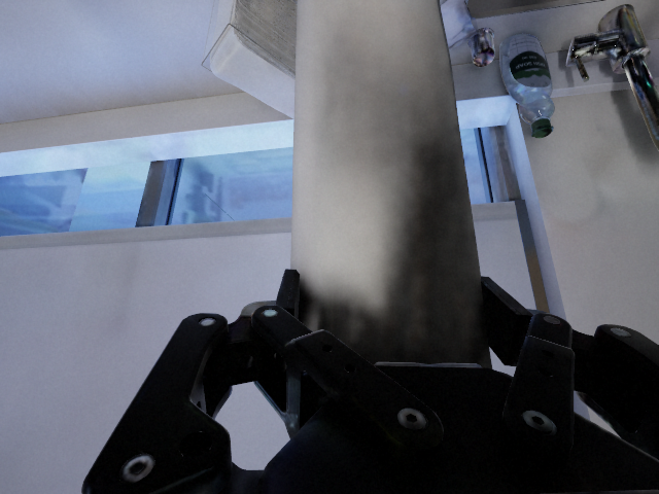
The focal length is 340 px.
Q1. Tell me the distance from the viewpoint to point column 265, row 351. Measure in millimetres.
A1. 108 mm

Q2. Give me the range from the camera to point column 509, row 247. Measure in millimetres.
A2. 669 mm

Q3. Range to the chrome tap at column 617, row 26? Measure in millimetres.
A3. 627 mm

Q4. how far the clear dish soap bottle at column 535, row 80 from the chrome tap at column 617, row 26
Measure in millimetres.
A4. 172 mm

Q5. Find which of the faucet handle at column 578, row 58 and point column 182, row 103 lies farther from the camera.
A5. Point column 182, row 103

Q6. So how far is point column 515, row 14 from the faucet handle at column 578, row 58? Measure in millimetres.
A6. 142 mm

